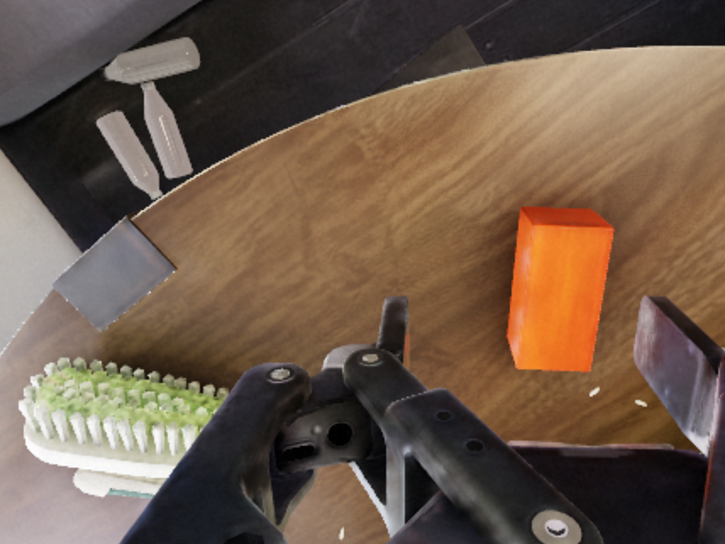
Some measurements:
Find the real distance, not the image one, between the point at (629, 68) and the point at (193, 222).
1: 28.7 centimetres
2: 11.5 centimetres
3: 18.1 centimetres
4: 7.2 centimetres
3

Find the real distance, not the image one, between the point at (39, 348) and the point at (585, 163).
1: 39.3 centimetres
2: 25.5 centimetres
2

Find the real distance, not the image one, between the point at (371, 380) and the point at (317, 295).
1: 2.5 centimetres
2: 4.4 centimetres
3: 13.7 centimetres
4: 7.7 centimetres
3

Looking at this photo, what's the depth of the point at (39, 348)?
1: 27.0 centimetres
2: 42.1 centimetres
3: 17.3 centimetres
1

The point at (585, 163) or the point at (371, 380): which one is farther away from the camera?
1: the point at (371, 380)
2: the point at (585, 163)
2

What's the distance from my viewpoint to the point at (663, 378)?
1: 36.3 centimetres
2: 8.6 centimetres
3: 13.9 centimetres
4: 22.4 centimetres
3

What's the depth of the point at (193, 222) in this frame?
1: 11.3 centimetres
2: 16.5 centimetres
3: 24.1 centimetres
3

